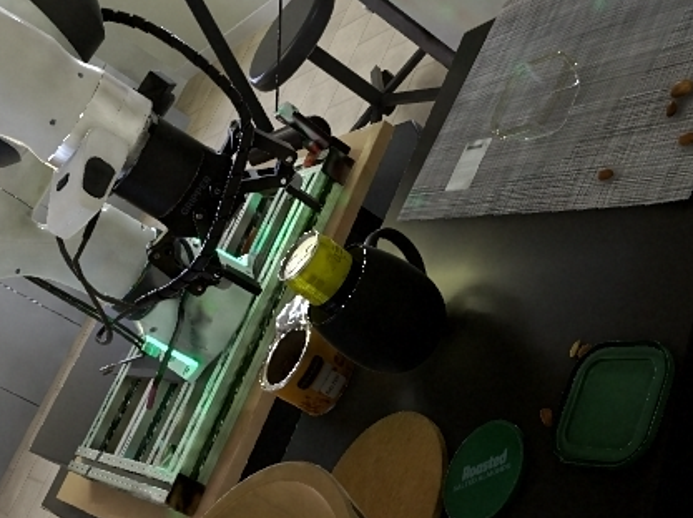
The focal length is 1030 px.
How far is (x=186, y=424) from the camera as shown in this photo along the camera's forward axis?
1316 mm

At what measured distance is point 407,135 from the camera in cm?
161.7

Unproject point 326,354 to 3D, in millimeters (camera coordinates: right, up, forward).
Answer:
(-20, -97, 1041)

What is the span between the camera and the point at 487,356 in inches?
34.56

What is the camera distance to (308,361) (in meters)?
1.03

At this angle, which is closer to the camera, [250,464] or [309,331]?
[309,331]

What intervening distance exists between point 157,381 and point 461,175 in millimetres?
470

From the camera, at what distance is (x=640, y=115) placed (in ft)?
2.86

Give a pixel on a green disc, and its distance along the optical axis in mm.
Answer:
[499, 469], 781 mm

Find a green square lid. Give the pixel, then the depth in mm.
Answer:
(625, 394), 715 mm

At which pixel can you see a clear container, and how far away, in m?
[525,98], 1.024 m

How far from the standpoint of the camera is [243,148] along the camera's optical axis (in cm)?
83.8

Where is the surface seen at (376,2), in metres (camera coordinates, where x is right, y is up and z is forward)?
(0.044, 0.382, 1.525)

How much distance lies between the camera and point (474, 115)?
112.9 centimetres

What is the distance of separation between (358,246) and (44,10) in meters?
0.34

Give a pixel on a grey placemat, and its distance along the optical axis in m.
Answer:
(624, 0), 0.993 m

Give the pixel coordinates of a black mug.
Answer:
(378, 316)

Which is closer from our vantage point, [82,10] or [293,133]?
[82,10]

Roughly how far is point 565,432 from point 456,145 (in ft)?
1.51

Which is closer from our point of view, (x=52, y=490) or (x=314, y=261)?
(x=314, y=261)

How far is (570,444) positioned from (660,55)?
366mm

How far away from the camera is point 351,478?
3.078ft
